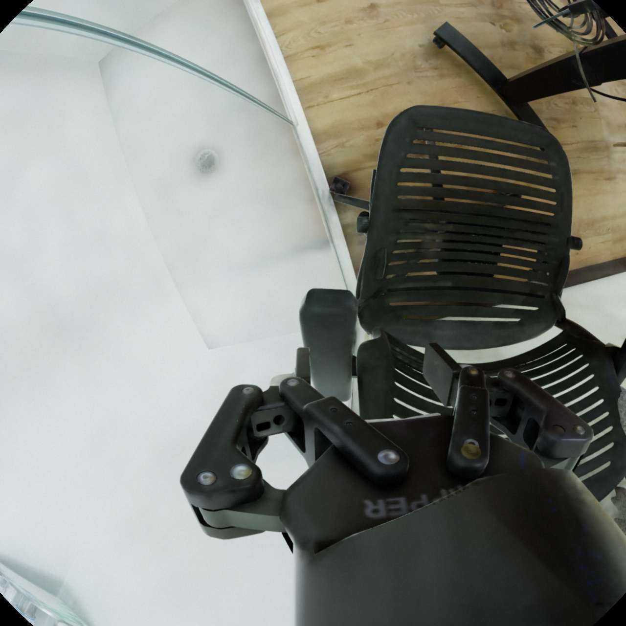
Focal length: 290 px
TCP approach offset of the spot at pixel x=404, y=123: 30.8 cm
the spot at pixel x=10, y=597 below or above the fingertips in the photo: below
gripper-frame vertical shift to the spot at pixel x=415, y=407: 15.6 cm down
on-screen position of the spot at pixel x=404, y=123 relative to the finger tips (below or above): above
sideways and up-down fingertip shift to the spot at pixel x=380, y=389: 5.6 cm to the right and 12.0 cm down
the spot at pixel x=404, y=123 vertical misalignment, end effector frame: 26.2 cm up
